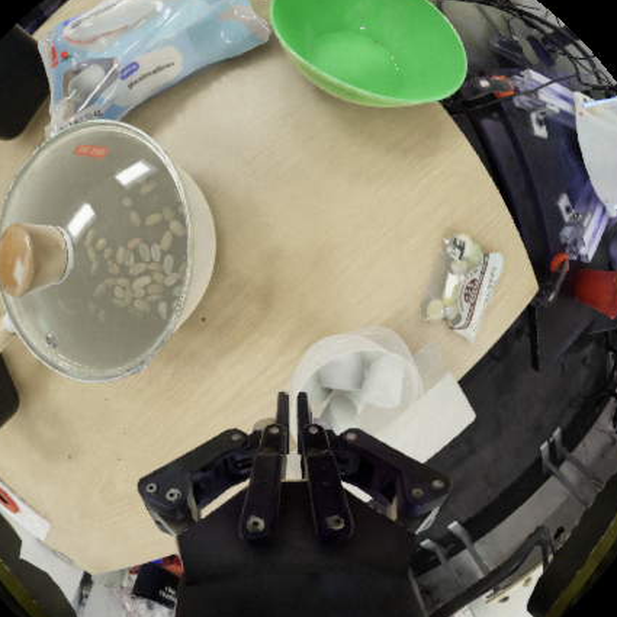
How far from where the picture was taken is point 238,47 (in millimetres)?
154

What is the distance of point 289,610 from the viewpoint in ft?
0.10

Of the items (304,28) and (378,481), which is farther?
(304,28)

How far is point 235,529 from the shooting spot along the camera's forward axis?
0.230 feet

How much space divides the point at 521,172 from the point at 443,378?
0.30 m

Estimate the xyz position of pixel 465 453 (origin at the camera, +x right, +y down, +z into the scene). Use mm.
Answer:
(967, 861, 1342)

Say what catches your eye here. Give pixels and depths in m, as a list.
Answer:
- green bowl [423, 58]: 0.168 m
- red cup [593, 291]: 0.275 m
- blue marshmallow bag [151, 41]: 0.111 m
- glass pot lid [76, 212]: 0.104 m

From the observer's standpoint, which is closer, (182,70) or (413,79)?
(182,70)

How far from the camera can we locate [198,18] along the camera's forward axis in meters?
0.12

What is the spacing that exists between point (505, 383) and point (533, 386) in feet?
1.09

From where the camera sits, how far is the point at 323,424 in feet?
0.45

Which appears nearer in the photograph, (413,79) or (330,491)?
(330,491)

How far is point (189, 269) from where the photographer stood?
5.21 inches

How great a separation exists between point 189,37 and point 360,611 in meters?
0.30

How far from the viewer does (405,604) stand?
0.04m

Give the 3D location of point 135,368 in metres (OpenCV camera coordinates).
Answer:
(-0.102, 0.035, 0.140)

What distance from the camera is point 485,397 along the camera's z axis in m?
1.25

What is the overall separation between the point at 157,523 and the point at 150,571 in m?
1.04
